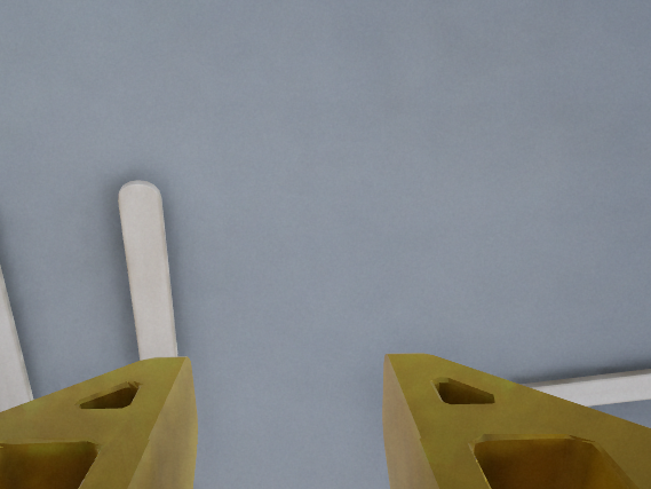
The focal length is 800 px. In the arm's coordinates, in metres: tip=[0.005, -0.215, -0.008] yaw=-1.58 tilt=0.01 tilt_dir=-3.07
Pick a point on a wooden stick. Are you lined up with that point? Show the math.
Wooden stick: at (144, 292)
Where the gripper would land: (284, 223)
Gap right in the picture ~ -0.023 m
Gap up in the picture ~ -0.011 m
Picture right, in the arm's axes = (cos(yaw), sin(yaw)) = (cos(-1.58), sin(-1.58)) = (-0.009, -1.000)
Picture up, in the arm's axes = (-sin(yaw), cos(yaw)) = (1.000, -0.009)
Move = gap right * picture right + gap up * picture up = -0.023 * (-0.009, -1.000) + (-0.011) * (1.000, -0.009) = (-0.011, 0.023) m
Goal = tip + move = (0.005, -0.215) + (-0.011, 0.023) = (-0.006, -0.192) m
Distance to move = sqrt((-0.011)**2 + 0.023**2) = 0.025 m
Lined up (within 0.02 m)? 0.025 >= 0.02, so no
